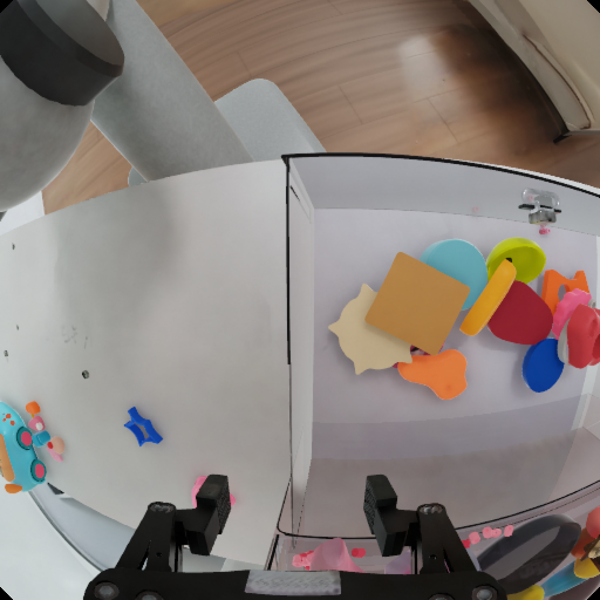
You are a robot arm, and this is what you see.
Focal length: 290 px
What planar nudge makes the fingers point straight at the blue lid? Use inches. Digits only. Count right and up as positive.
8.6, 1.2
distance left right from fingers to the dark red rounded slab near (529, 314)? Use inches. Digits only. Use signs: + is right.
7.3
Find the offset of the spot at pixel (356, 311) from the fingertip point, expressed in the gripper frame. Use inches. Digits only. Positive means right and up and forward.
1.6, 3.1, 4.0
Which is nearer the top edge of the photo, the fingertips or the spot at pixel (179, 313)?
the spot at pixel (179, 313)
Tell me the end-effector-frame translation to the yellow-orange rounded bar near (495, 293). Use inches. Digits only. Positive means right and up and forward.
5.4, 3.5, 2.7
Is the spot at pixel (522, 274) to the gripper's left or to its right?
right
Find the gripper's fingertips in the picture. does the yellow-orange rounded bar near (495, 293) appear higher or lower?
higher
